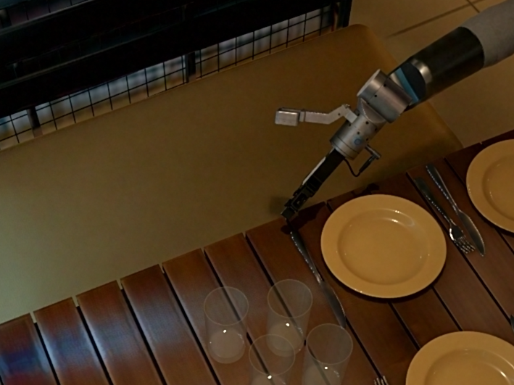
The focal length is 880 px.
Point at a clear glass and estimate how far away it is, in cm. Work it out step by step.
Pixel: (233, 336)
Edge pixels: (205, 325), (247, 325)
Size in pixels = 247 - 205 = 42 px
Real size ≈ 6.9 cm
Distance = focal length × real size / size in pixels = 880 × 6.9 / 42 = 144.6 cm
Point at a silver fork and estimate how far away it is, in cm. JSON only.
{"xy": [455, 230], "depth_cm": 163.6}
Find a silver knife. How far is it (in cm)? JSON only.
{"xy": [340, 315], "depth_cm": 157.2}
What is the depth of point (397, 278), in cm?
159.8
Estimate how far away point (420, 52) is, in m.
1.530
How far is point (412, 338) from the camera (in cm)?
154.7
